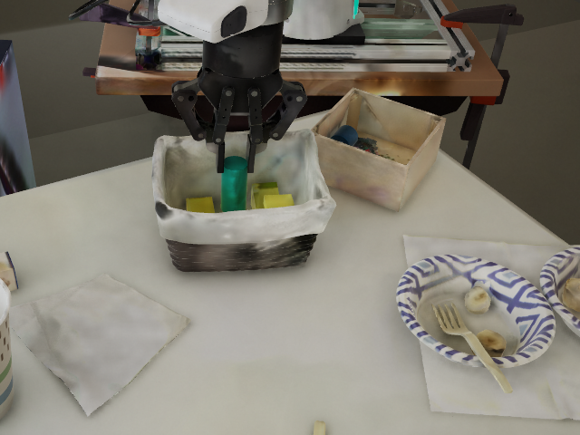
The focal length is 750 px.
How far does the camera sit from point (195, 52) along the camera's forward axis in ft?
3.54

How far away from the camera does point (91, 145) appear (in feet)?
7.27

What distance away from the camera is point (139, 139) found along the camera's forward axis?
2264 millimetres

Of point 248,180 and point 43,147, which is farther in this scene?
point 43,147

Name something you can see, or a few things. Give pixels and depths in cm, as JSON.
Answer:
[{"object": "white napkin", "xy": [96, 333], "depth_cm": 70.1}, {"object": "green cylinder block", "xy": [233, 181], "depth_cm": 79.5}, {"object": "wooden box", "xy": [394, 181], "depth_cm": 86.9}, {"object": "fork", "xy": [483, 355], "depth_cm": 66.7}]

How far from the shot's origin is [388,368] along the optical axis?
2.297 feet

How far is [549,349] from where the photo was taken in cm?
73.3

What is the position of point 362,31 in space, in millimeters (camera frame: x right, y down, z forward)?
(110, -281, 1132)

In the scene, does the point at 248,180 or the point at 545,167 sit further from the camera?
the point at 545,167

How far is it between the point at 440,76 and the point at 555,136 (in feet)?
4.87

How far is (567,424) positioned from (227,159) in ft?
1.37

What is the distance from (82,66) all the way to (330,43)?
1.68 meters

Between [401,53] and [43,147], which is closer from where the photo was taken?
[401,53]

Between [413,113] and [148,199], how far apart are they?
35.3 cm

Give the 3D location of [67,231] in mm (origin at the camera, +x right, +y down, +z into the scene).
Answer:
(-245, 15, 817)

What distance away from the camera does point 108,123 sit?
91.20 inches

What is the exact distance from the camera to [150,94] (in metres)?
1.09

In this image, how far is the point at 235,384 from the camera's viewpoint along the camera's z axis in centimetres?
67.1
